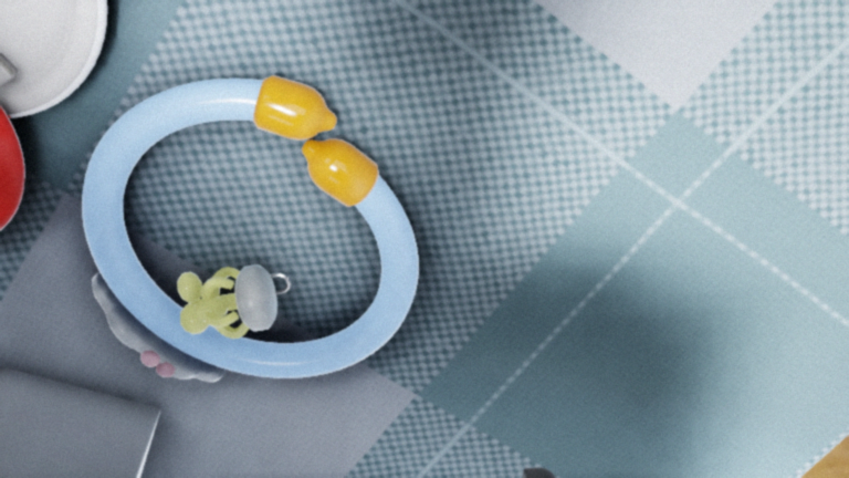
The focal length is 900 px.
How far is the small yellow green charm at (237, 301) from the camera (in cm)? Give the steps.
True span ≈ 1.6 cm
Edge pixels: (184, 306), (276, 299)
Span in the image = sqrt((276 - 184)^2 + (306 - 299)^2) = 92 px
Depth = focal length * true span / span in the image = 900 * 1.6 / 92 = 15.7 cm
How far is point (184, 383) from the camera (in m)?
0.18
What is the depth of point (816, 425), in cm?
18.8
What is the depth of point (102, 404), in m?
0.17
